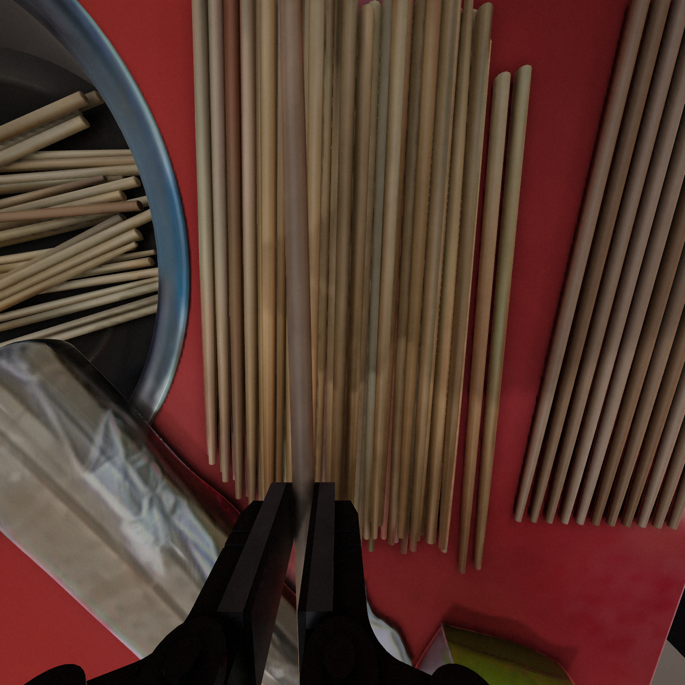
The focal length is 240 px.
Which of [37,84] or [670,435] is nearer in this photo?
[670,435]

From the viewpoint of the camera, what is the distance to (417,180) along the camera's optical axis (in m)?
0.122

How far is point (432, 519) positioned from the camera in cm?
15.2

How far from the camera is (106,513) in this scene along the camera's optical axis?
0.435 feet

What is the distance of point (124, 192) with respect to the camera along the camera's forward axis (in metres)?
0.193

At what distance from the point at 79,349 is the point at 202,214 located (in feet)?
0.619

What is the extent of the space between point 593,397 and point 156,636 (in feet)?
1.026

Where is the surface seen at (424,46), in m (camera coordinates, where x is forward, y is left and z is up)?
(0.114, -0.038, 0.138)

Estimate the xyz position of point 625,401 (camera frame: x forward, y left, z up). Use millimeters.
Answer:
(150, -173, -36)

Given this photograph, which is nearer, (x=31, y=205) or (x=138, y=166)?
(x=138, y=166)

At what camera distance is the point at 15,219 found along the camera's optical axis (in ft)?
0.589

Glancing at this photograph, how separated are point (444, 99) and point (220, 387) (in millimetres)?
186

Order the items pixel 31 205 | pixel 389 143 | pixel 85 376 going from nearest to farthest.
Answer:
pixel 389 143, pixel 85 376, pixel 31 205

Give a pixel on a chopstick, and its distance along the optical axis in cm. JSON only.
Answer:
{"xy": [291, 166], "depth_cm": 6.4}

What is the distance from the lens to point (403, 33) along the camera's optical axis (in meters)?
0.112

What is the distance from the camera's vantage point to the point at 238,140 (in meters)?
0.125

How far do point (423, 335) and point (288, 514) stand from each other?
0.329ft

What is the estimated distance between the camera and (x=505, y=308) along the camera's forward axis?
0.459ft
